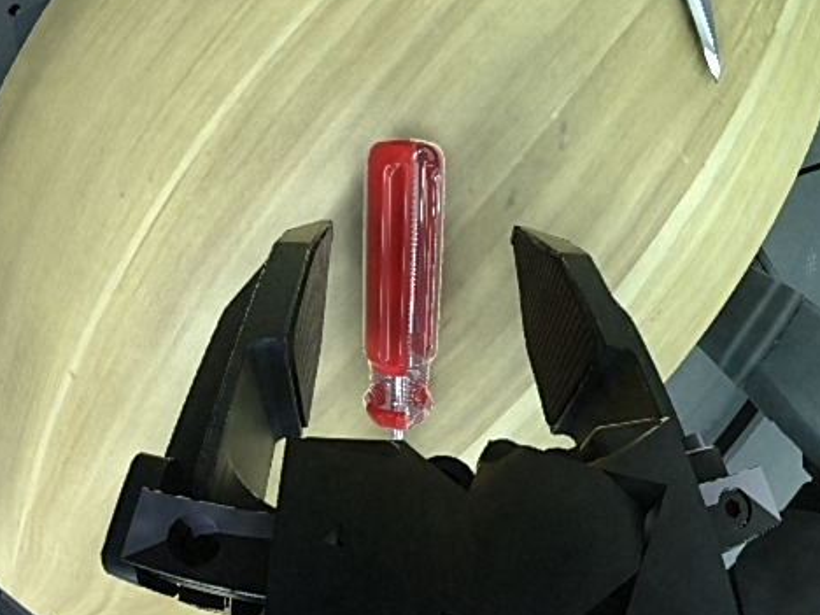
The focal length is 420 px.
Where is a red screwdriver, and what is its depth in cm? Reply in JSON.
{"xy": [398, 330], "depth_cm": 11.1}
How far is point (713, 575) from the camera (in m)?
0.018
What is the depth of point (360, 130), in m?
0.122
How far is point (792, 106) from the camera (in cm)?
11.8
